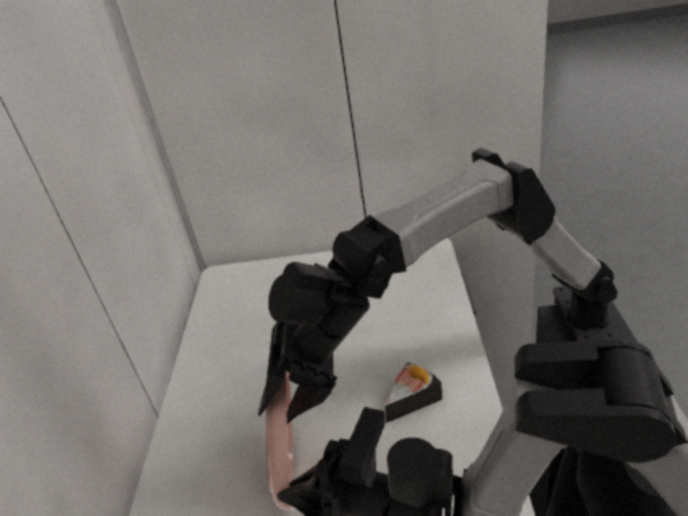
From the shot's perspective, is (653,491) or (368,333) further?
(368,333)

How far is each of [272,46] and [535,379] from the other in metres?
0.85

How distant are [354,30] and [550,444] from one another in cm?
86.3

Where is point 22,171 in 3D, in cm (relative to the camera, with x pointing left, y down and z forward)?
(40.7, -10.9, 74.8)

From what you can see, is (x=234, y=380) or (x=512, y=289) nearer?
(x=234, y=380)

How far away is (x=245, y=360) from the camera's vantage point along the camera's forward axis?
3.766 feet

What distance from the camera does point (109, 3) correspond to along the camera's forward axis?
1127 millimetres

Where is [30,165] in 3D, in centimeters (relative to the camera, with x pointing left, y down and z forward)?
(40.7, -11.9, 76.8)

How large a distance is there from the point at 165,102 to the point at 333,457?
824mm

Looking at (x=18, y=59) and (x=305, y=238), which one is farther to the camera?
(x=305, y=238)

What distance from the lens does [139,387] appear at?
1.00 meters

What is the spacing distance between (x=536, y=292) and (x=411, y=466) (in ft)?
6.00

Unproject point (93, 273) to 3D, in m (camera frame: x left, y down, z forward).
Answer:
(0.380, 0.023, 0.898)

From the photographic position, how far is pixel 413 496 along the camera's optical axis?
643mm

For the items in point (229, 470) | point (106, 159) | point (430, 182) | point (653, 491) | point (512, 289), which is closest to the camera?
point (653, 491)

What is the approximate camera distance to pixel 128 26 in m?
1.12

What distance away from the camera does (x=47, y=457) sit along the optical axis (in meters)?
0.72

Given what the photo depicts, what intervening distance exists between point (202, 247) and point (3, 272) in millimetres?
727

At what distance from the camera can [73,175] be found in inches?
34.75

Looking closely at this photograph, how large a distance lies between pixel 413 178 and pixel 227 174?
41.0 centimetres

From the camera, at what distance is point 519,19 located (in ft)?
3.76

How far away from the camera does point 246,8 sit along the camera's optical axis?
3.633 feet

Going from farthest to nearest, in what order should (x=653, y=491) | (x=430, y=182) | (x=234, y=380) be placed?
(x=430, y=182) → (x=234, y=380) → (x=653, y=491)
